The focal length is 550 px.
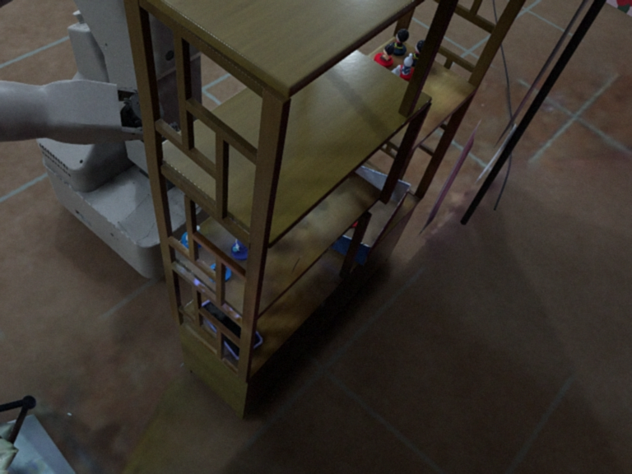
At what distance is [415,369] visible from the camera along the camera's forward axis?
1.745 meters

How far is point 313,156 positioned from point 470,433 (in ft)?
3.789

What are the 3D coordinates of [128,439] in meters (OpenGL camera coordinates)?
(-0.518, -0.559, -1.518)

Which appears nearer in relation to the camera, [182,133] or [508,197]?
[182,133]

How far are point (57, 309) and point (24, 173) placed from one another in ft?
1.897

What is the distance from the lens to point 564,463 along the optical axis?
1641 millimetres

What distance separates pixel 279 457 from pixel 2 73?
185.0 cm

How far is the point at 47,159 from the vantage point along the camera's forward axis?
1657 millimetres

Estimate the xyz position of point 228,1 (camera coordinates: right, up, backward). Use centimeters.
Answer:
(-9.4, 25.4, -59.0)

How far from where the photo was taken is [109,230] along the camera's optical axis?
1.671 m

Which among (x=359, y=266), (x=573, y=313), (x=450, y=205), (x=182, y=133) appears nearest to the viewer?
(x=182, y=133)

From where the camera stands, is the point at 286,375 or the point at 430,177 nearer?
the point at 430,177

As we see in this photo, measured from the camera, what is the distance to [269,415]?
1.605 metres

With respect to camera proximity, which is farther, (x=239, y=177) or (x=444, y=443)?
(x=444, y=443)

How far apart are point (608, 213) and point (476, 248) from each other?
2.089 feet

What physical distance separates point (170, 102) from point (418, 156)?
116.5 centimetres

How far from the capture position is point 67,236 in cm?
184.6

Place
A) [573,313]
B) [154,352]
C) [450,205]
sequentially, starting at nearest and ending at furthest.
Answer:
[154,352], [573,313], [450,205]

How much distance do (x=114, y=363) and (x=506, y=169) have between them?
5.509 feet

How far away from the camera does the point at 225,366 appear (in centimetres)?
130.6

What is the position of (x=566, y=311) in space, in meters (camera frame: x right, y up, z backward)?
(0.888, -0.264, -1.943)

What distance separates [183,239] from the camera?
1112 mm

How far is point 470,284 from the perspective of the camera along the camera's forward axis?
195.4cm
